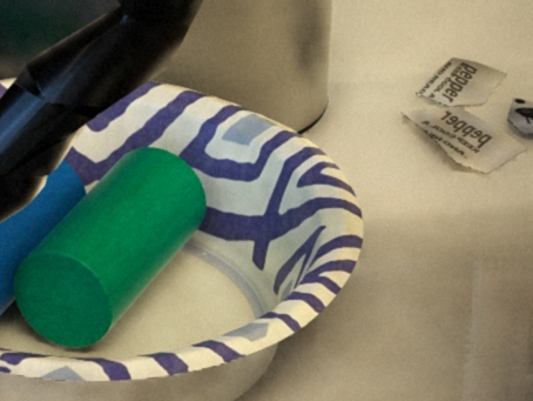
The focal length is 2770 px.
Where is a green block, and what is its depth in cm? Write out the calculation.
Position in the image: (148, 186)
Edge pixels: (72, 209), (150, 284)
Size in the image = √((150 - 72)² + (284 - 209)²) = 108 px
Real size ≈ 2.9 cm
Distance from the camera = focal length × real size / size in the image = 2770 × 2.9 / 108 = 74.4 cm
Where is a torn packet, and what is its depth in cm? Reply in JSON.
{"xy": [453, 126], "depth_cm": 83.8}
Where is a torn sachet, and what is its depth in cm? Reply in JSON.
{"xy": [444, 88], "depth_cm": 85.6}
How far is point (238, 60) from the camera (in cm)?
81.0
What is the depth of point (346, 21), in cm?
89.9
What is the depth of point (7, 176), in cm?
30.6
